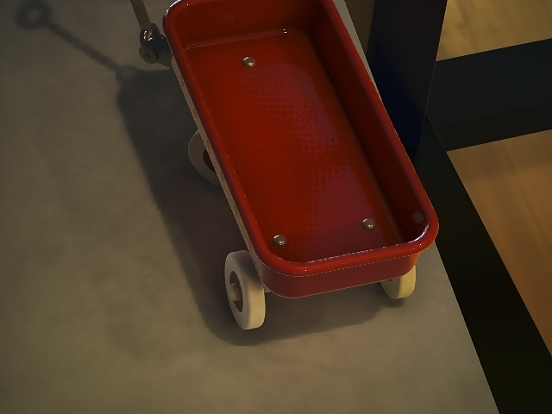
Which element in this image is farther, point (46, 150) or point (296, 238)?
point (46, 150)

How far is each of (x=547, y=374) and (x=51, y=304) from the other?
2.738 ft

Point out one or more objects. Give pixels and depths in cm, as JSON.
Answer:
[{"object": "red toy wagon", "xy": [274, 147], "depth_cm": 61.1}]

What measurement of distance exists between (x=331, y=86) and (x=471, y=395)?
3.80 inches

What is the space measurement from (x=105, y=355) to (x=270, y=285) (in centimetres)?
5.0

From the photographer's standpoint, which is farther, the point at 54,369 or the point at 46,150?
the point at 46,150

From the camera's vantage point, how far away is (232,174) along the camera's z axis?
1.907 ft

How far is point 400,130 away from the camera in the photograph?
4.918 feet

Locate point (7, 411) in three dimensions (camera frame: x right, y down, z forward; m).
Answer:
(-0.069, 0.053, 0.578)

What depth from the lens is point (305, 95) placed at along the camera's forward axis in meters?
0.625

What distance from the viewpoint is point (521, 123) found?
1564 millimetres

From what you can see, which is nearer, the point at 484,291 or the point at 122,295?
the point at 122,295

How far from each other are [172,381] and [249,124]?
0.076m

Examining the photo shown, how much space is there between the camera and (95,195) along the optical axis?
62.9cm

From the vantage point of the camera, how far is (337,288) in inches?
22.83

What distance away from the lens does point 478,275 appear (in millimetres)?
1449

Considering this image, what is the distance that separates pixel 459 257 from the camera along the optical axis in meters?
1.457

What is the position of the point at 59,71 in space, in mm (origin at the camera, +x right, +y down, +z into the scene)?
(-64, -40, 660)
